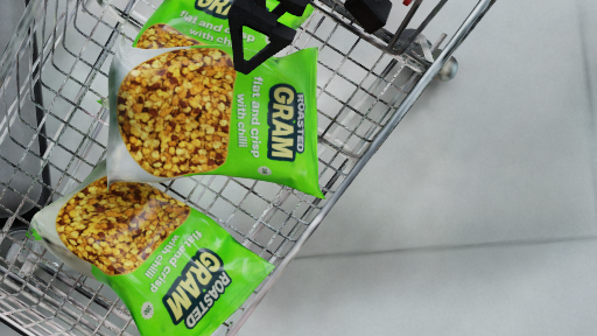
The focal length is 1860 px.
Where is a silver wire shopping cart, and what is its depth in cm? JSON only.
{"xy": [25, 253], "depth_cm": 233.0}
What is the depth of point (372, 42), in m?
2.04
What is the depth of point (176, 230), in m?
1.95
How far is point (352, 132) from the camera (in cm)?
203.1
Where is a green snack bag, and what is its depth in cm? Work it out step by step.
Position in the image: (227, 118)
Edge pixels: (109, 112), (318, 119)
Size in the image = √((318 - 109)² + (119 - 112)²) = 209 px
Actual size ≈ 22.2 cm
Depth = focal length · actual size / size in the image = 1860 · 22.2 / 209 = 197.6 cm
